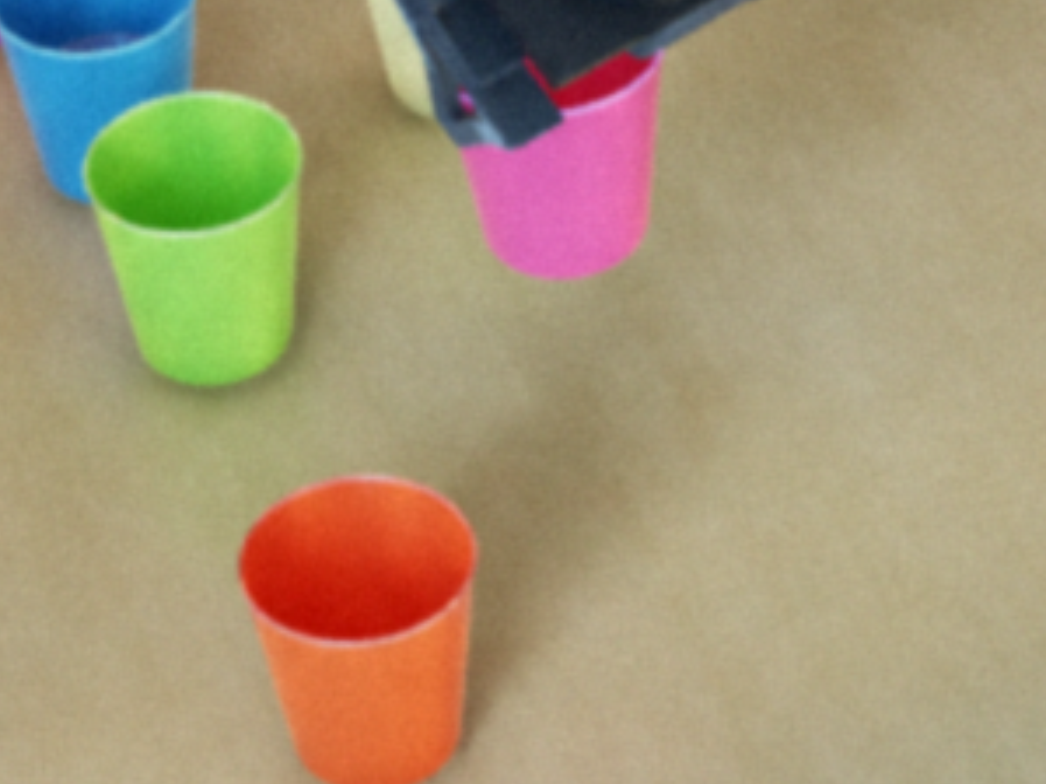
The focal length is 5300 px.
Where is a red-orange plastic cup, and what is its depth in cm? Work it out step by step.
Position in the image: (400, 603)
Edges: (259, 635), (468, 635)
Apparent size = 468 − 259 = 209 px
True size ≈ 6.6 cm
Depth = focal length × true size / apparent size = 5300 × 6.6 / 209 = 167.4 cm
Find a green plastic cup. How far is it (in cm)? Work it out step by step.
Position in the image: (166, 225)
Edges: (192, 91), (192, 384)
Apparent size = 384 − 91 = 293 px
True size ≈ 10.2 cm
Depth = focal length × true size / apparent size = 5300 × 10.2 / 293 = 184.5 cm
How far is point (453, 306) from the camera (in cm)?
187.8
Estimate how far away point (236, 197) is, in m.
1.872
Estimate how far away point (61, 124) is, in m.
1.904
